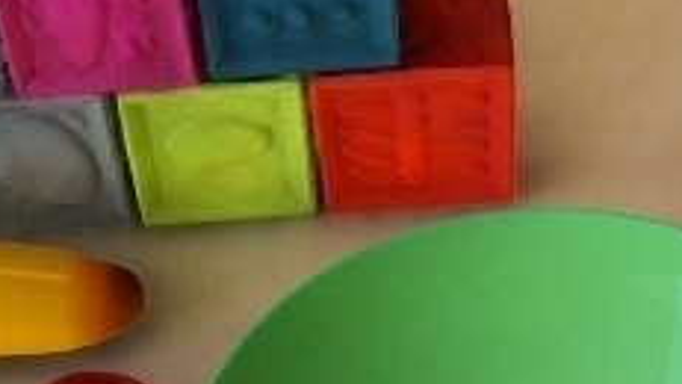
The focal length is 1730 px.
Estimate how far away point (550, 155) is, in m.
0.541
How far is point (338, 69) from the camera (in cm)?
50.0
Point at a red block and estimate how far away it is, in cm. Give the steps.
Position in the image: (394, 113)
Edges: (310, 92), (516, 78)
Size in pixels = sqrt((516 - 310)**2 + (92 - 78)**2) = 206 px
True size ~ 5.9 cm
Distance from the camera = focal length * true size / size in pixels = 1730 * 5.9 / 206 = 49.5 cm
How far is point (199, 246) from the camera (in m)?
0.530
